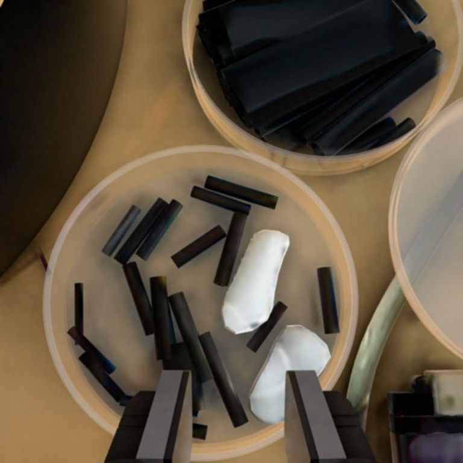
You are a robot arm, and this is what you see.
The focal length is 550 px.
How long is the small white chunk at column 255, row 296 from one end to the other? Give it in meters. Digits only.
0.033
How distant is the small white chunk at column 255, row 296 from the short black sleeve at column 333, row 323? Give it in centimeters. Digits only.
2.5
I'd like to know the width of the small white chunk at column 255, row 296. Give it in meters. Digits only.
0.013
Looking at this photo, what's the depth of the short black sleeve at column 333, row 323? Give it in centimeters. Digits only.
16.8
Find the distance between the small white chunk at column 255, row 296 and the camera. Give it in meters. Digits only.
0.167
